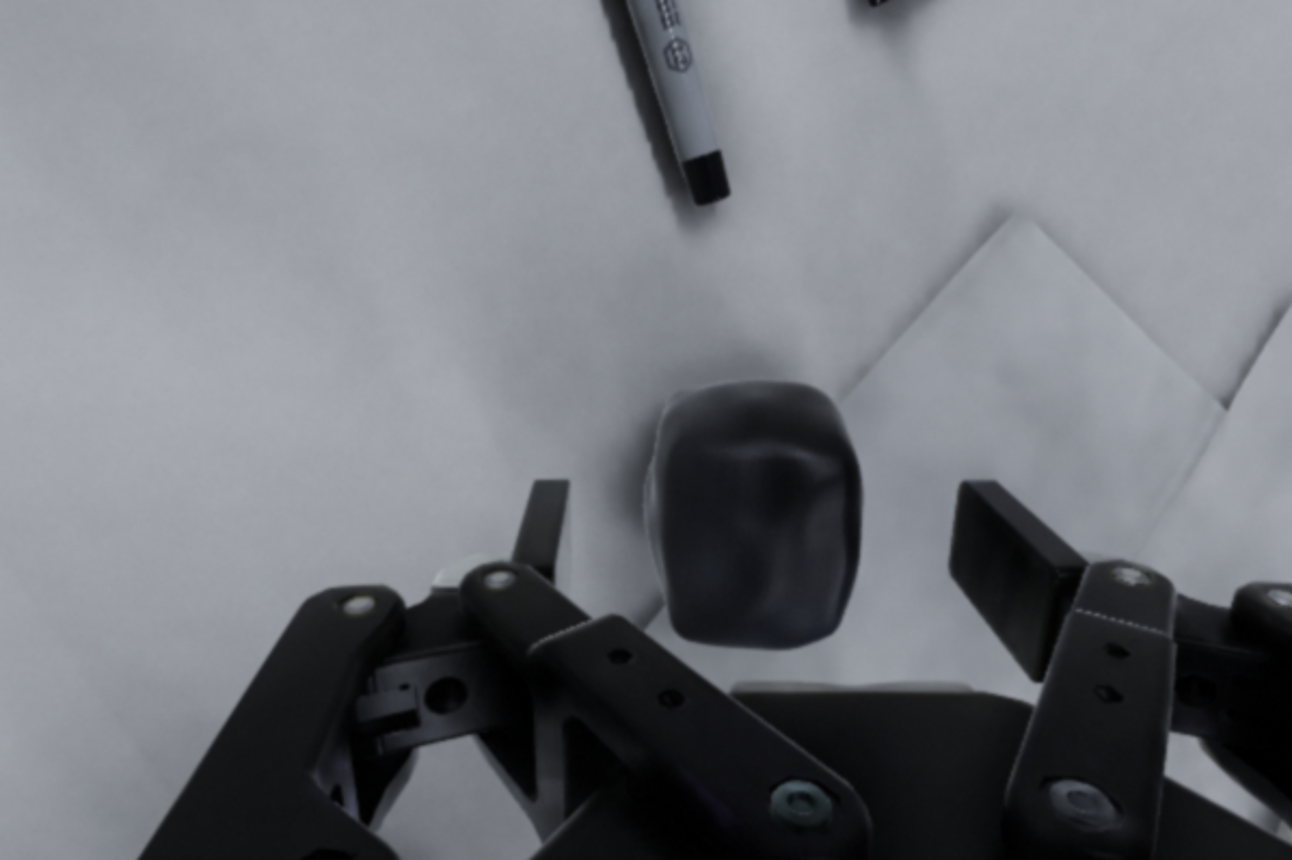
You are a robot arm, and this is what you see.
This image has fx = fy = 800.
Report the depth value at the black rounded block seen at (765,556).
15.7 centimetres
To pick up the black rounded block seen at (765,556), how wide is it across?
4.5 centimetres
